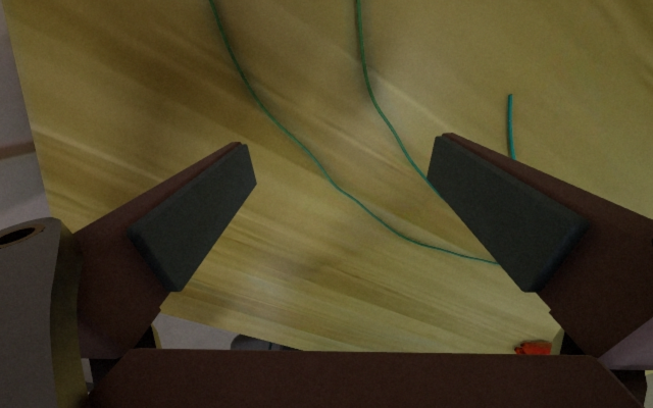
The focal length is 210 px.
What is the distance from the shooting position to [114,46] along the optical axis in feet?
0.48

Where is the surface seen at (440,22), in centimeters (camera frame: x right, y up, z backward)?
(7.3, 11.6, -13.6)

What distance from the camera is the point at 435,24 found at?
137 mm

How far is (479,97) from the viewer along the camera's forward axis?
159 millimetres

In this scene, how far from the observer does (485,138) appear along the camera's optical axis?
0.17 meters

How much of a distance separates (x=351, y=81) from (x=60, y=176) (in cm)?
28.1

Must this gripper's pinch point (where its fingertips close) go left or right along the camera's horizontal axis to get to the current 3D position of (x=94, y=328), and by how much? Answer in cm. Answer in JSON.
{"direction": "left", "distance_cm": 4.6}

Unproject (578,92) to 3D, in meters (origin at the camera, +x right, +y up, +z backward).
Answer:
(0.185, 0.082, -0.156)

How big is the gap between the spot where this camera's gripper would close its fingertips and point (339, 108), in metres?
0.08

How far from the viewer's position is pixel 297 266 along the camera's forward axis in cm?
26.3

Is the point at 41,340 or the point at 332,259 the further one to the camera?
the point at 332,259

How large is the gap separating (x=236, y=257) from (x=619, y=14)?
0.37 metres

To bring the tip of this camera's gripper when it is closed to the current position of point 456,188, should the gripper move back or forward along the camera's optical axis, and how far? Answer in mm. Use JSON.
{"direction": "back", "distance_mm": 34}

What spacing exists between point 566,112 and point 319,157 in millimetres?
195

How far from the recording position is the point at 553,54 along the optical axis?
5.67 inches

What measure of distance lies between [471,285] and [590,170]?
168mm

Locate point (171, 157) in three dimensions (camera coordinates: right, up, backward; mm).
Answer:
(-137, 41, -188)

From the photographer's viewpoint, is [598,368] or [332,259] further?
[332,259]

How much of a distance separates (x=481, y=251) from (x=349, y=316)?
0.20 m

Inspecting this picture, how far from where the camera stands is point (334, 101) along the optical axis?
162 mm

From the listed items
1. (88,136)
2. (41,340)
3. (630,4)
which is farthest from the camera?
(88,136)

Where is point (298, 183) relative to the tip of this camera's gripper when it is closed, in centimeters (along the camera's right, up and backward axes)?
(-3.3, -0.6, -9.4)

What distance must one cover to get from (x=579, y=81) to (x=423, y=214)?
144 millimetres

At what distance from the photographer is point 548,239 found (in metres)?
0.04

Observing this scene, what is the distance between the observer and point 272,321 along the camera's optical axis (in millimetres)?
332

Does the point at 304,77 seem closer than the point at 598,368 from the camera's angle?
No

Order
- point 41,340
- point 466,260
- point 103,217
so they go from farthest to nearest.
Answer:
point 466,260, point 103,217, point 41,340
